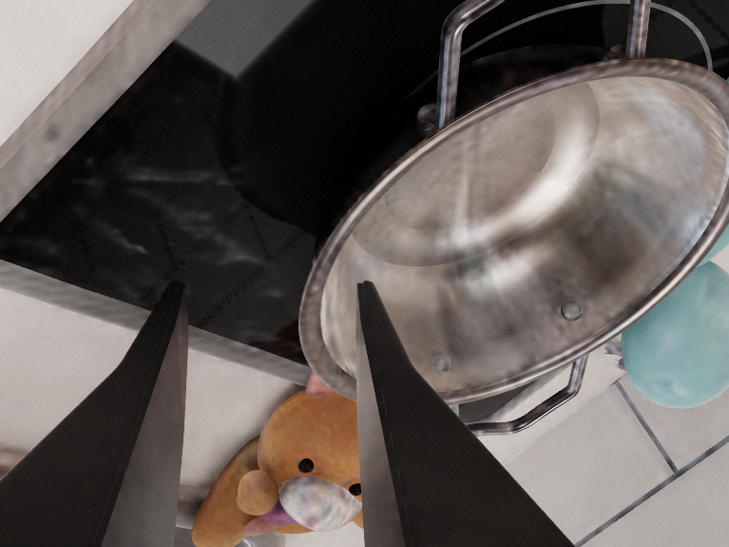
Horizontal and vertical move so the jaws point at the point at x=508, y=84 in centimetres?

Right: 4.1 cm and up: 4.2 cm.

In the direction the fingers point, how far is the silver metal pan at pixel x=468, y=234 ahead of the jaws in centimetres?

5.3 cm.

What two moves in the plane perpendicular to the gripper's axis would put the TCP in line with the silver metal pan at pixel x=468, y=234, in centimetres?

Right: 4.4 cm and down: 1.1 cm.

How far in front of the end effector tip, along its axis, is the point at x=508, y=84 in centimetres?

0.5 cm.

